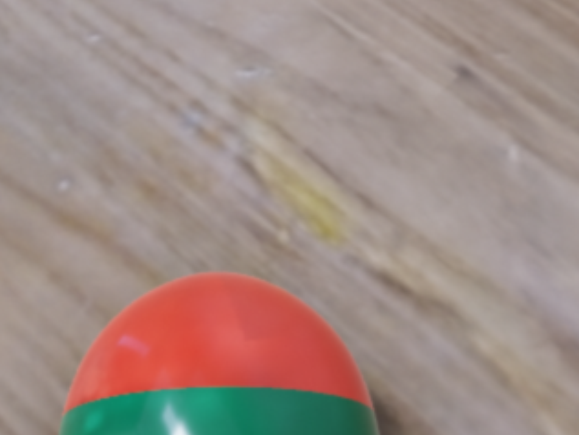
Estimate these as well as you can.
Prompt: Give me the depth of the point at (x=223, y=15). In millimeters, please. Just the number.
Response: 263

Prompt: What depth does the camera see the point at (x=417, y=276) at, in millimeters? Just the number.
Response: 225

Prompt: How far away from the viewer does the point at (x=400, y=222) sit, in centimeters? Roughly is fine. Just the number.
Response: 23

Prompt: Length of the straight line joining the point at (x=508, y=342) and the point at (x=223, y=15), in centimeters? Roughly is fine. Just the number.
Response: 11

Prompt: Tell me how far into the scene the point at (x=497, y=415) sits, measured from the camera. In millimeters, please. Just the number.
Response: 209

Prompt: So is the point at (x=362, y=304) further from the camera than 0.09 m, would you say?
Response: yep

